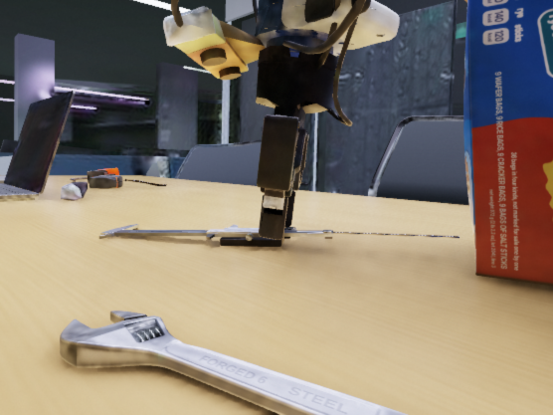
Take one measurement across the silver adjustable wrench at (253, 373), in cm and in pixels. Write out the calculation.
True size ≈ 12.1 cm
Endpoints: (63, 329), (359, 398)
Apparent size = √((359 - 63)² + (398 - 329)²) = 304 px
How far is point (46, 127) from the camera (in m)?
0.822
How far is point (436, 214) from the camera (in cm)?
64.6
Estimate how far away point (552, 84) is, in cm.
26.3
